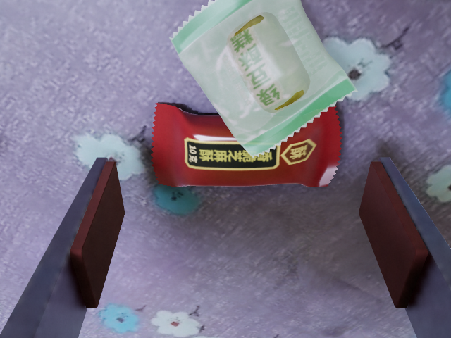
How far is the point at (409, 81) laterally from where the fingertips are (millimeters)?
The lateral shift required before the jaws line up with the point at (409, 81) is 59 mm to the right.
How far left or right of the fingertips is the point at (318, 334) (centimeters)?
The sideways correction needed to align the end effector with the point at (318, 334) is 4.7 cm to the right.
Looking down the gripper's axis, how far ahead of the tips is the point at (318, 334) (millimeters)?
The along-axis distance from the fingertips to the point at (318, 334) works out to 26 mm.
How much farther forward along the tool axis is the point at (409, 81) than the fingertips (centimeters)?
The forward distance from the fingertips along the tool axis to the point at (409, 81) is 2.4 cm.
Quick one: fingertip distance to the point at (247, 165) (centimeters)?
The Euclidean distance from the gripper fingertips to the point at (247, 165) is 0.9 cm.
